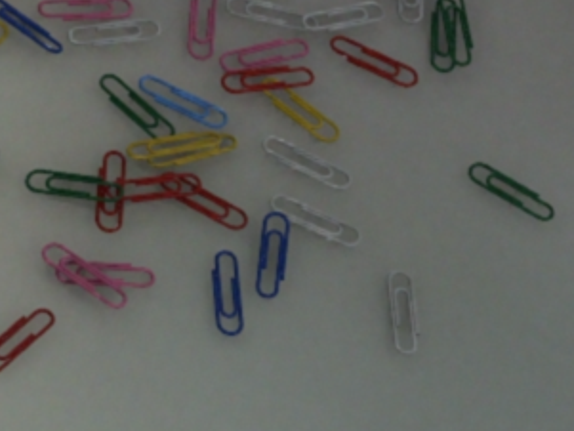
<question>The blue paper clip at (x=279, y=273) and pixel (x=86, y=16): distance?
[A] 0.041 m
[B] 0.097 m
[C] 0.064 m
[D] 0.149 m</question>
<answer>B</answer>
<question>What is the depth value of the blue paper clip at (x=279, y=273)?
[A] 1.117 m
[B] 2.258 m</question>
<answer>A</answer>
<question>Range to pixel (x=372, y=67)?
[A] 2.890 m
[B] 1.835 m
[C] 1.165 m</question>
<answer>C</answer>
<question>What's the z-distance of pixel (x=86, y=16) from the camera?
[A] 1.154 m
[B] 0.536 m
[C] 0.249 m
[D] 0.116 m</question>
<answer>A</answer>
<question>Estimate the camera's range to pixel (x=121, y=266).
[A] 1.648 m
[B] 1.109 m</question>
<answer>B</answer>
